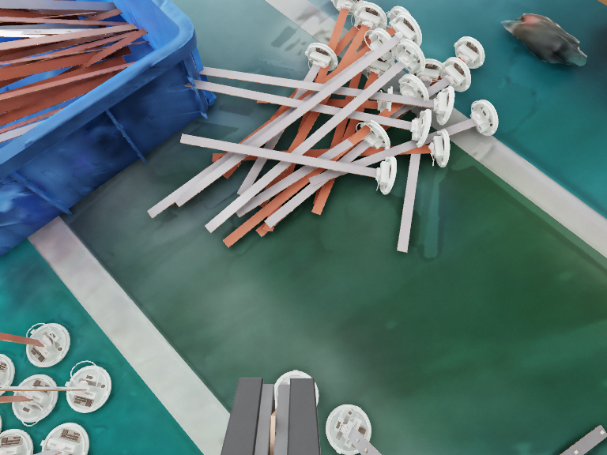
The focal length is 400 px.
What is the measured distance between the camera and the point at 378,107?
1.533 ft

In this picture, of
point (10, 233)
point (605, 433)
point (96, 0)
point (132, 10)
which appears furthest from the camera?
point (96, 0)

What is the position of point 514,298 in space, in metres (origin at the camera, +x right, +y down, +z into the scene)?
(0.219, 0.074, 0.415)

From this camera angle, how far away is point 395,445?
0.369 m

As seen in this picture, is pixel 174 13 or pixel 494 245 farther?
pixel 494 245

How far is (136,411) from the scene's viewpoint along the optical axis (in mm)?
379

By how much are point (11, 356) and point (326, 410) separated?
0.314 meters

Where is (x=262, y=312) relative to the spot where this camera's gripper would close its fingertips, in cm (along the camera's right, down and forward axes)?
(-3.4, 3.3, 29.7)

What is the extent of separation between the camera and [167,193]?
45.8cm

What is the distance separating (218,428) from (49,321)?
20.5 cm

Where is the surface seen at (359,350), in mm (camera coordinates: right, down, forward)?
(55, 122, 398)

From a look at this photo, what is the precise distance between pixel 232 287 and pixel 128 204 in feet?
0.512

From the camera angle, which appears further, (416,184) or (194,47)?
(416,184)

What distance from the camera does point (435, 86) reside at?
0.467 m

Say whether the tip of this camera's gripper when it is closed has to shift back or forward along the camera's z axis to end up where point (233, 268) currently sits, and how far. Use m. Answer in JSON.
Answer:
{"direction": "forward", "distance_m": 0.313}

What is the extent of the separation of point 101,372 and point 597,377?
1.575ft

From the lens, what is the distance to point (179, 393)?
384 mm

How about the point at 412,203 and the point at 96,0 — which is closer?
the point at 412,203

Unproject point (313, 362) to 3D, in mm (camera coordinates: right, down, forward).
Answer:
(10, 133, 394)

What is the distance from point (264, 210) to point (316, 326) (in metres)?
0.134

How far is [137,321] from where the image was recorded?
0.408 meters

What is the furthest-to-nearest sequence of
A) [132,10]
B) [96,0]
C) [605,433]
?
[96,0], [132,10], [605,433]

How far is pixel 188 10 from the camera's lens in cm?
55.3

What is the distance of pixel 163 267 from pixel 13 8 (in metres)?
0.339

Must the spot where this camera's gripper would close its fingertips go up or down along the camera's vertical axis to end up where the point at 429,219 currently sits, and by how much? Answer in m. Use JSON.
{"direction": "up", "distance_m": 0.063}

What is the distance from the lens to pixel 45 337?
39.0 centimetres

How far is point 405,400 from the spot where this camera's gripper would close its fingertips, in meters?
0.309
